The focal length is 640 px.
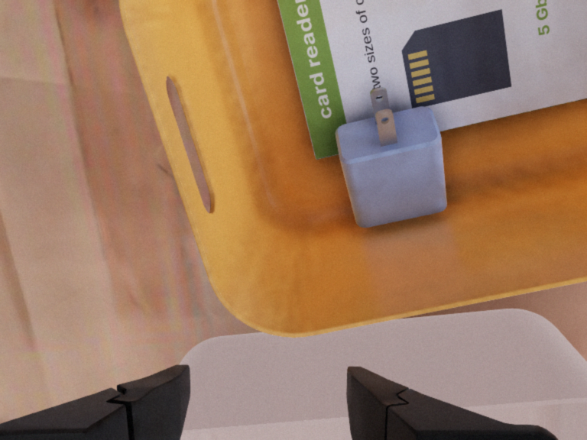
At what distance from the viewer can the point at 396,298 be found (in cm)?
21.9

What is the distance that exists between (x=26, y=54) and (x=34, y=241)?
0.283 ft

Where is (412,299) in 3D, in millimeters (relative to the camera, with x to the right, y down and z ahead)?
(40, 27, 216)

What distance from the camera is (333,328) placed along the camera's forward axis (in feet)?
0.701

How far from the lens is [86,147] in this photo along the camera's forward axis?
11.08 inches

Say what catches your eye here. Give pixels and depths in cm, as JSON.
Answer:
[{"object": "lavender block", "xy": [403, 161], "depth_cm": 23.8}]

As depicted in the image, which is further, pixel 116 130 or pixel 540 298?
pixel 540 298

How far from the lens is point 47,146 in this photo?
282mm

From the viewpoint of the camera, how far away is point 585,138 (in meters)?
0.267

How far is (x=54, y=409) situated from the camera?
135 mm

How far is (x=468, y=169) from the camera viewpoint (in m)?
0.274

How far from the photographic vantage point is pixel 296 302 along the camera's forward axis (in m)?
0.232

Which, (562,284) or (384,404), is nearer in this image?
(384,404)

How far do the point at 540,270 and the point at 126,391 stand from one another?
138 mm

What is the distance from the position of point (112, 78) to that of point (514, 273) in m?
0.179

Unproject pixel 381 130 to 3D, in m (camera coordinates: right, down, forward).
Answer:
(0.032, -0.033, 0.231)

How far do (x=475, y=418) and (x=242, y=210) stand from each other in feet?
0.477

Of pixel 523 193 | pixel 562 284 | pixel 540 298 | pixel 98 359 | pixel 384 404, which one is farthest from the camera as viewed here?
pixel 98 359
